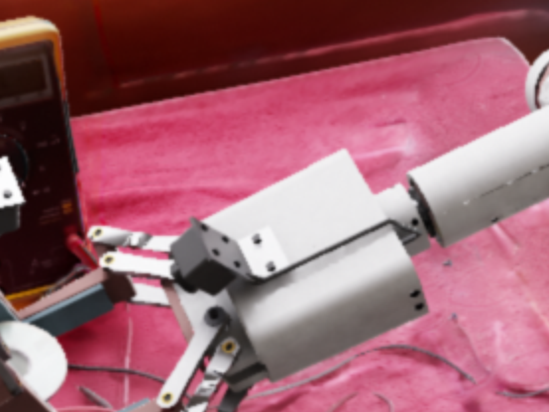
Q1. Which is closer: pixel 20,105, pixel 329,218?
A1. pixel 329,218

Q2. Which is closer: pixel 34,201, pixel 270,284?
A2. pixel 270,284

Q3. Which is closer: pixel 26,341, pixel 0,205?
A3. pixel 0,205

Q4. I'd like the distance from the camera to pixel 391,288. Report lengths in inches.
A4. 29.7

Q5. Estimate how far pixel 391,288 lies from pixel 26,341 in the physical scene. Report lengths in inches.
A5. 6.7

